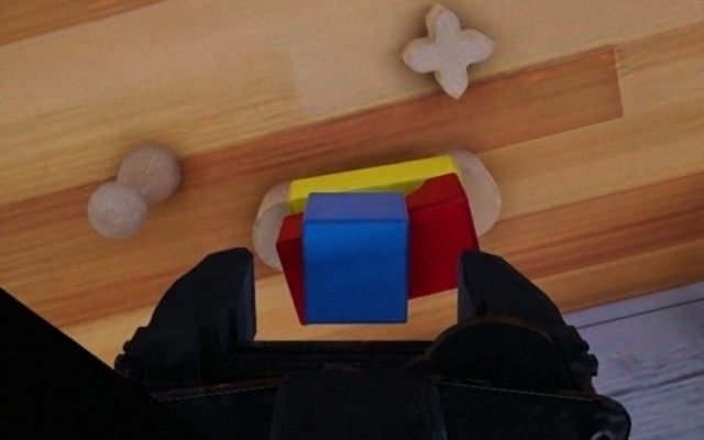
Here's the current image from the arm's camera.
Would you say the blue cube near x=361, y=274 is behind the spot at x=507, y=8, depth-wise, from the camera's view? Answer yes or no.
no
distance camera the wooden cross block near x=450, y=62
Measure in inches.
11.5 inches
depth of the spot at x=257, y=421
Measure in inches.
5.9 inches
Where along the depth axis is the spot at x=290, y=157, counting from the camera (inches)?
12.9 inches
